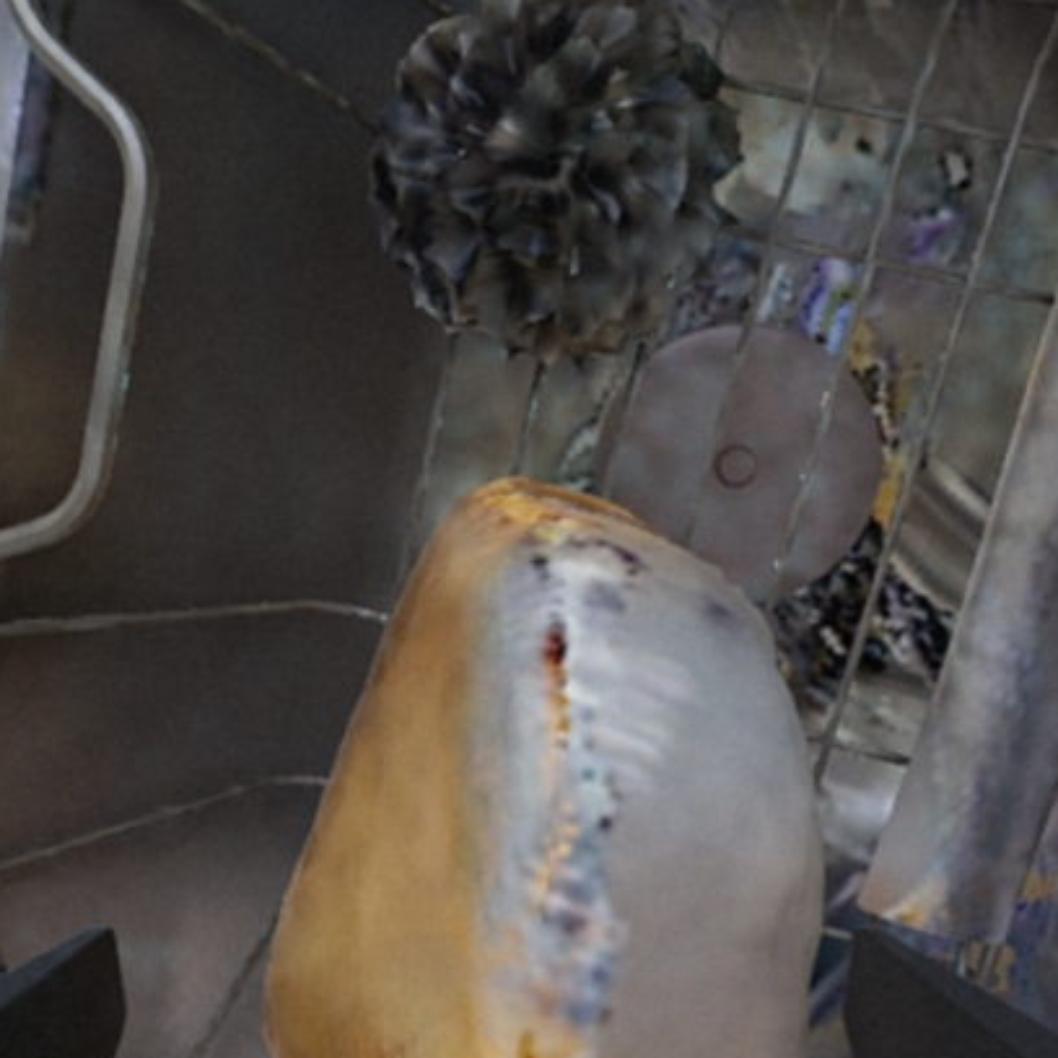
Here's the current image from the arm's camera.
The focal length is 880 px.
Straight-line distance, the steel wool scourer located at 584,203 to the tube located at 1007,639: 13.3 centimetres.
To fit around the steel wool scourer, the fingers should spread 7.9 centimetres.
